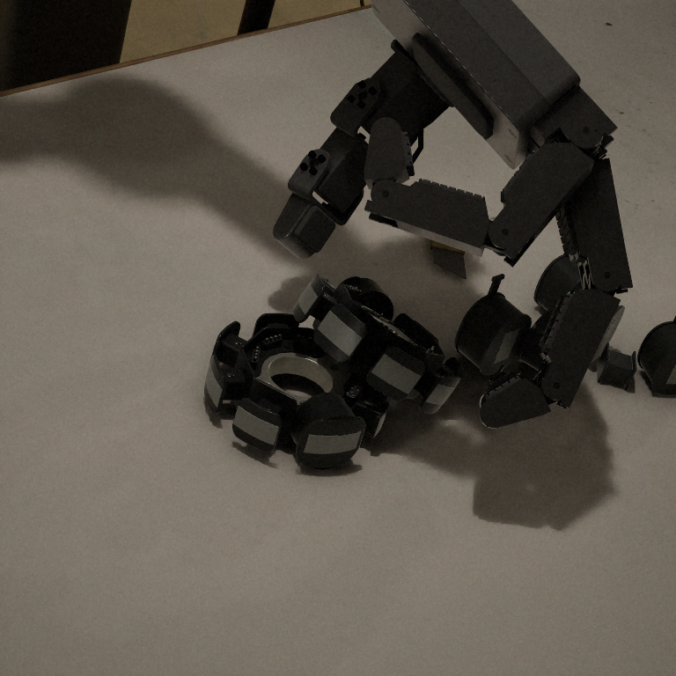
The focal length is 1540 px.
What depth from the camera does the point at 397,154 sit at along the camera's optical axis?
639 millimetres

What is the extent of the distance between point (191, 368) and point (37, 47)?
1.848 ft

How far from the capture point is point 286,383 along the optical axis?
72.4 cm

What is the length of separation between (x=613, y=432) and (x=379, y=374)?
14.6 cm

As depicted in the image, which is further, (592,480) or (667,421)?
(667,421)

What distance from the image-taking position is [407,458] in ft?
2.310

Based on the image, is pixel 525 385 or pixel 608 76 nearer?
pixel 525 385

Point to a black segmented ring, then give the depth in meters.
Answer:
(398,356), 0.678 meters

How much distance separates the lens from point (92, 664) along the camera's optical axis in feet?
1.855

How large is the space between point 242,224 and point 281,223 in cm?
8.0

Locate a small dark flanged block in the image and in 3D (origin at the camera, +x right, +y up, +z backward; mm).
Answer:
(619, 371), at (144, -17, -786)

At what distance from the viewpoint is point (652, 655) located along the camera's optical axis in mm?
645

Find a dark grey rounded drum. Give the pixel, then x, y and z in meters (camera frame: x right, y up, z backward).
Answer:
[499, 326], at (0.079, 0.005, -0.747)

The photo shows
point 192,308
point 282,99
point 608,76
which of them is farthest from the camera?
point 608,76

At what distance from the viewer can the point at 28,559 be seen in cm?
59.7

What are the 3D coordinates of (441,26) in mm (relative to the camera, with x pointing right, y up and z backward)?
(43, 128, -632)

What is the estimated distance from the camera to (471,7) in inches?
24.86

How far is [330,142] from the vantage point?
74.6cm

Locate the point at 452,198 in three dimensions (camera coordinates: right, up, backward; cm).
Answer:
(4.7, 5.8, -63.4)

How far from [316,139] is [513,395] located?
30.6cm
